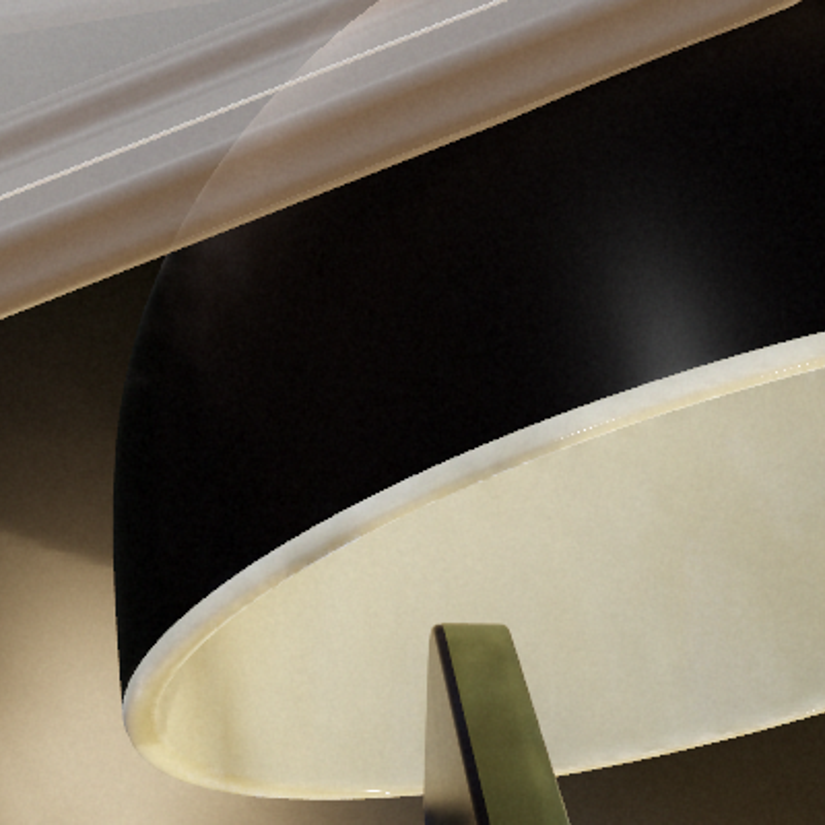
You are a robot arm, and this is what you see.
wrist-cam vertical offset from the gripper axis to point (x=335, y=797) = 3.0 centimeters down.
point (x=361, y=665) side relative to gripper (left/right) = Right.
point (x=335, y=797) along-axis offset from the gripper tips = 2.4 centimeters.
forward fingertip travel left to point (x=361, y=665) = 3.6 centimeters.
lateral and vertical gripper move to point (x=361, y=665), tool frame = 1.8 centimeters to the right, 2.0 centimeters down.
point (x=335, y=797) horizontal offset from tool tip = 1.5 centimeters to the right.
